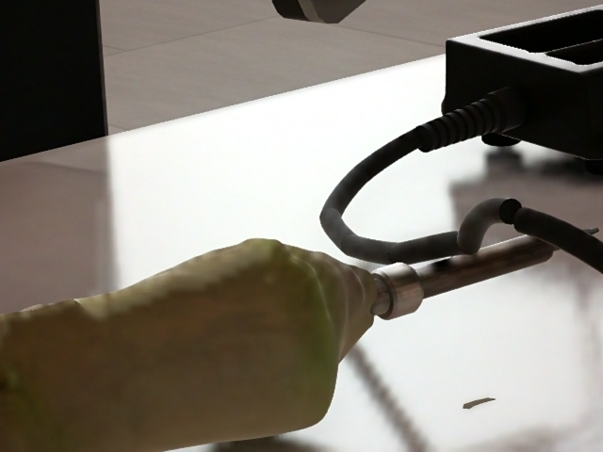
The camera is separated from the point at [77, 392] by 56 centimeters.
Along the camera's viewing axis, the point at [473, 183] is 80 centimeters out.
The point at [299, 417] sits 60 centimeters from the camera.
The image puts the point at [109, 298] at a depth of 58 centimeters.
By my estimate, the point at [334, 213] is 72 centimeters from the camera.
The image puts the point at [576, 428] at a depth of 61 centimeters.
